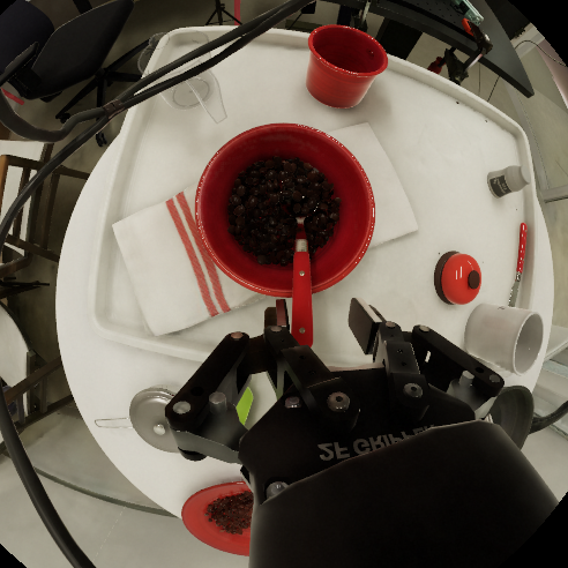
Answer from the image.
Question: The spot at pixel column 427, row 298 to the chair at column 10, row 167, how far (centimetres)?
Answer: Roughly 136.5 cm in a straight line.

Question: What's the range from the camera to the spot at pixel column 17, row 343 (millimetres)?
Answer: I'd say 553 mm.

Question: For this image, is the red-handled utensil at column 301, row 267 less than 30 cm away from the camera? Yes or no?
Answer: yes

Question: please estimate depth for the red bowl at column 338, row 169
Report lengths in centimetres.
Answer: I'd say 23.5 cm.

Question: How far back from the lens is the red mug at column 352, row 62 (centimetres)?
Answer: Roughly 24.1 cm from the viewpoint.

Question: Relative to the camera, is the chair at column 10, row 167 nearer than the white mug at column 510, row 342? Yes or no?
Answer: no

